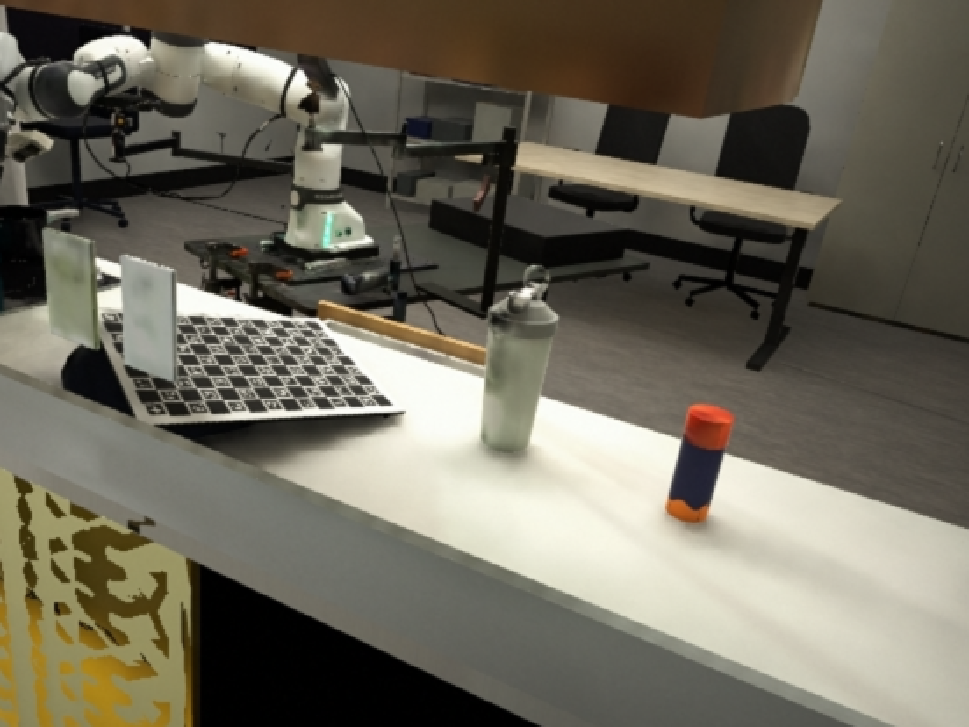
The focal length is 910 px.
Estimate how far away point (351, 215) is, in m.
2.213
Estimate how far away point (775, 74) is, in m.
0.734
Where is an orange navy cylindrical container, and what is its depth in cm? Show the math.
Pixel: (696, 506)
Edge pixels: (684, 521), (713, 405)
Size in the image = sqrt((713 - 684)^2 + (521 - 405)^2) = 120 px
Physical size ≈ 14.4 cm
Distance from the camera = focal length * physical size / size in the image = 910 * 14.4 / 120 = 109.2 cm
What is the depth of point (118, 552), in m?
1.029
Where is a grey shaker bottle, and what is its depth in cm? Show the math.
Pixel: (504, 415)
Edge pixels: (514, 452), (525, 270)
Size in the image = sqrt((525 - 514)^2 + (452 - 270)^2) = 182 px
Physical size ≈ 24.1 cm
Distance from the camera = focal length * physical size / size in the image = 910 * 24.1 / 182 = 120.5 cm
